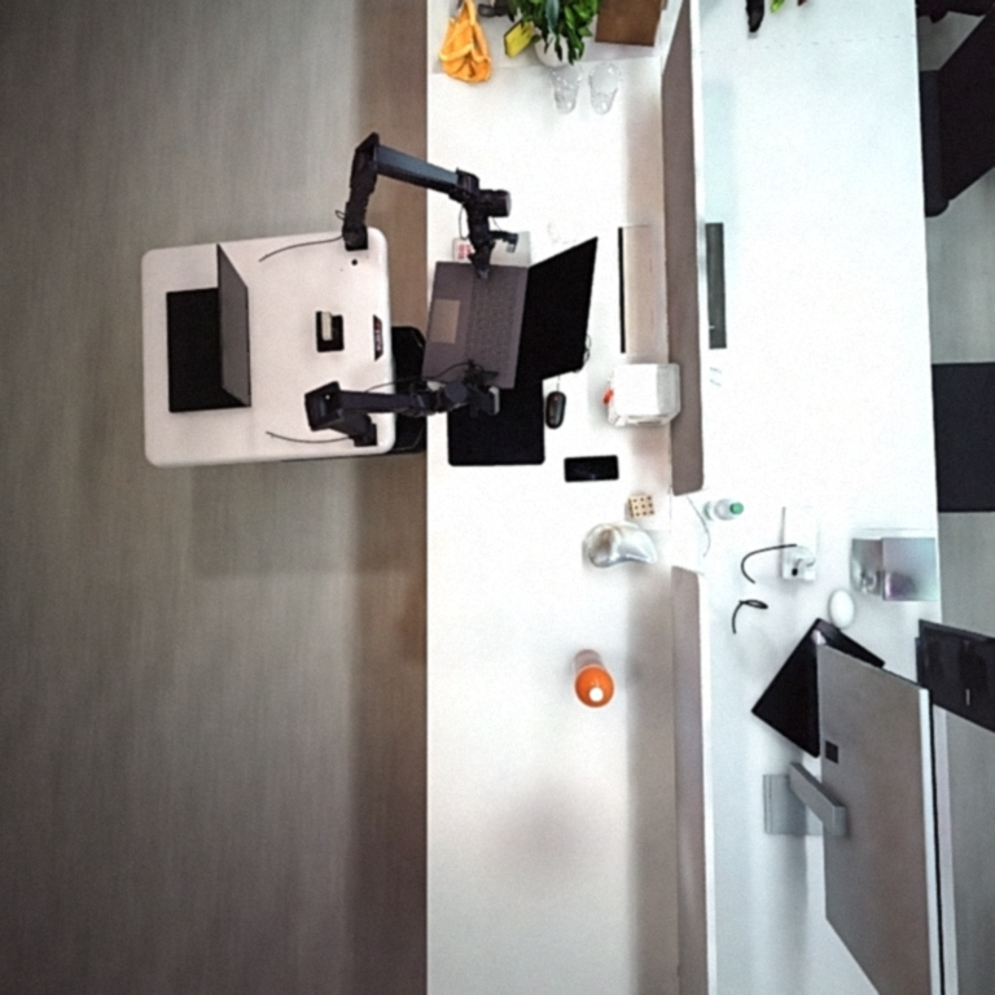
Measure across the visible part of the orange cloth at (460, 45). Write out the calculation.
Real span ≈ 21.3 cm
Edge pixels: (452, 18), (473, 82)
Apparent span = √((473 − 452)² + (82 − 18)²) = 67 px
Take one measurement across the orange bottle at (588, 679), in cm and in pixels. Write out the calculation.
Real span ≈ 9.0 cm
Edge pixels: (574, 687), (607, 670)
Apparent span = √((607 − 574)² + (687 − 670)²) = 37 px
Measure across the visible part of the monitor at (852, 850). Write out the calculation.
Real span ≈ 68.0 cm
Edge pixels: (844, 651), (857, 962)
Apparent span = √((857 − 844)² + (962 − 651)²) = 311 px
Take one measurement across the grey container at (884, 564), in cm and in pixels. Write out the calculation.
Real span ≈ 15.5 cm
Edge pixels: (894, 537), (894, 601)
Apparent span = 601 − 537 = 64 px
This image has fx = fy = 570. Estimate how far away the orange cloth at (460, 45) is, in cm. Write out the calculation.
Distance from the camera = focal length × real span ÷ apparent span = 570 × 21.3 ÷ 67 = 181.2 cm
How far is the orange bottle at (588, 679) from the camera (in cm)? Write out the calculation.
Distance from the camera = focal length × real span ÷ apparent span = 570 × 9.0 ÷ 37 = 138.6 cm
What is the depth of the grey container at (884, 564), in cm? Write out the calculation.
Distance from the camera = focal length × real span ÷ apparent span = 570 × 15.5 ÷ 64 = 138.0 cm
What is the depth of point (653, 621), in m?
1.607
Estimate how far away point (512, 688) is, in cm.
163.5
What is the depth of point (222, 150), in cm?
260.7
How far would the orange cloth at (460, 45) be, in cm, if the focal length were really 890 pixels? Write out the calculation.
Distance from the camera = focal length × real span ÷ apparent span = 890 × 21.3 ÷ 67 = 282.9 cm
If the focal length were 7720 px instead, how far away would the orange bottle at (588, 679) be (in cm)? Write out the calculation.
Distance from the camera = focal length × real span ÷ apparent span = 7720 × 9.0 ÷ 37 = 1877.8 cm
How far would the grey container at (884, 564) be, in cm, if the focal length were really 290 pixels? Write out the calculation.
Distance from the camera = focal length × real span ÷ apparent span = 290 × 15.5 ÷ 64 = 70.2 cm
